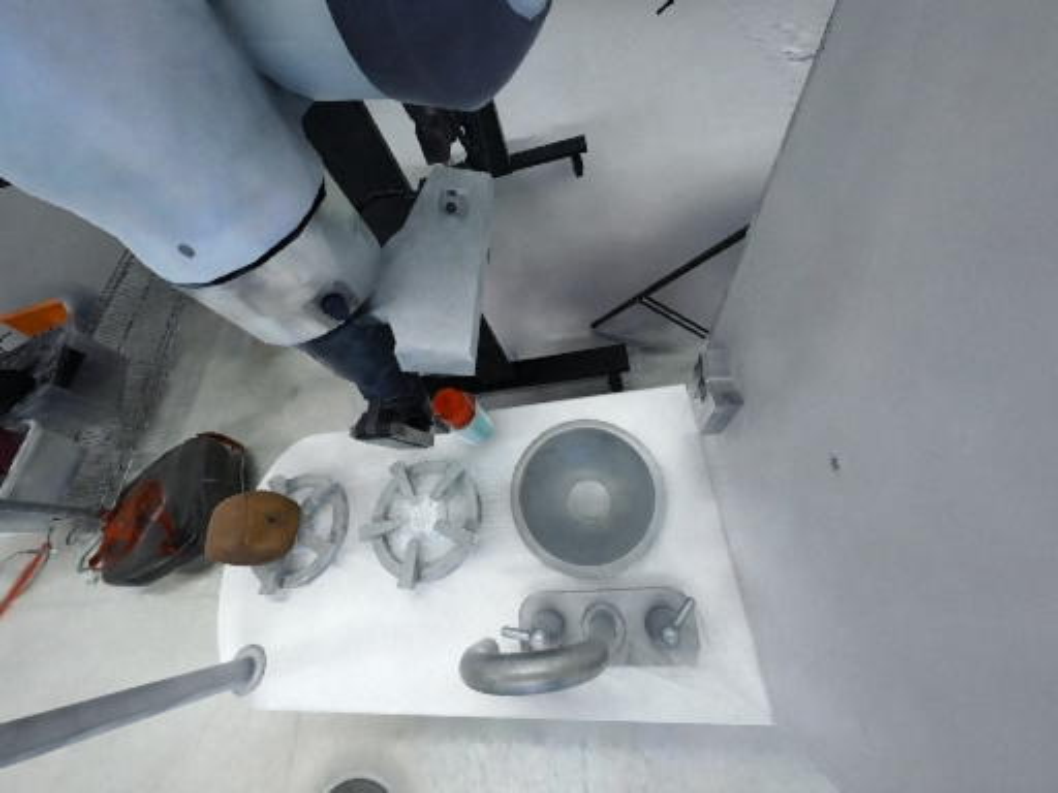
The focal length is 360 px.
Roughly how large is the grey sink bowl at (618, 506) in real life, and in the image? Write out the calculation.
Actual size ~ 16.3 cm
Opposite edges: (588, 419), (588, 577)
Size in pixels = 577 - 419 = 158 px
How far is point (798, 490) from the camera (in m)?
0.20
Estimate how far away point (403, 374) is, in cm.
27.0
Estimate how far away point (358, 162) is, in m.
0.40
